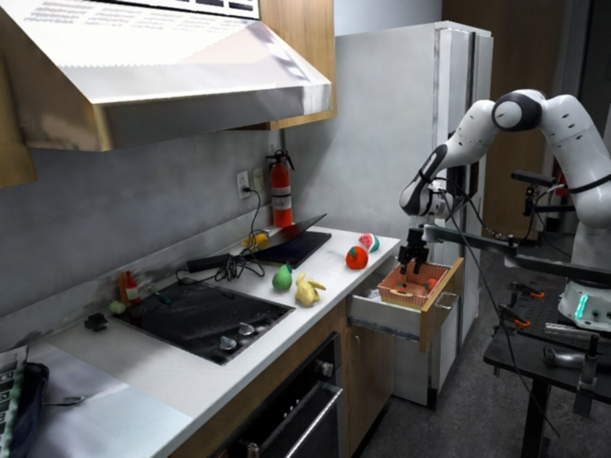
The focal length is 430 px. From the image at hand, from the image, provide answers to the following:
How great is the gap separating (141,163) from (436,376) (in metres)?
1.562

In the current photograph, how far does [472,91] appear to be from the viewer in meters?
1.902

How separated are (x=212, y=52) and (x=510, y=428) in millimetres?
1969

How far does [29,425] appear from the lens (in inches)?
33.44

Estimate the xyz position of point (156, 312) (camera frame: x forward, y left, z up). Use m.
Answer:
(1.325, 0.455, -0.254)

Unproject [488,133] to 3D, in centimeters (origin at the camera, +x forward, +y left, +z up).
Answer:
(126.3, -53.3, 27.9)

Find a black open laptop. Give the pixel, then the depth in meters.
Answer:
(270, 254), 1.680 meters

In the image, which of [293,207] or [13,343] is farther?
[293,207]

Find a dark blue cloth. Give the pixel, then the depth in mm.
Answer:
(25, 420), 852 mm

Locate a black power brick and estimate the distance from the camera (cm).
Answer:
[208, 264], 160.5 cm

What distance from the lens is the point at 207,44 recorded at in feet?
3.335

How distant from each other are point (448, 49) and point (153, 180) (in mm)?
1138

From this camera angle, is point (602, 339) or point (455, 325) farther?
point (455, 325)

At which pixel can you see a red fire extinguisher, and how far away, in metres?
[276,180], 1.948 metres

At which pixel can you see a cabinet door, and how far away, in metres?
[374, 373], 1.810 metres

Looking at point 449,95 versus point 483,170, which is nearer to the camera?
point 449,95

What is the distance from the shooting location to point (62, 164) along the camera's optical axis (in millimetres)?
1224

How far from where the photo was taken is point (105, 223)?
53.52 inches

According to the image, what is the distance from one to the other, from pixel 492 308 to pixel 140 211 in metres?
2.402

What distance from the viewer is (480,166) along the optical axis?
2213mm

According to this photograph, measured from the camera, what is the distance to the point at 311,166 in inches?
79.42

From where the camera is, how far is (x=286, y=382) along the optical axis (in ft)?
3.949
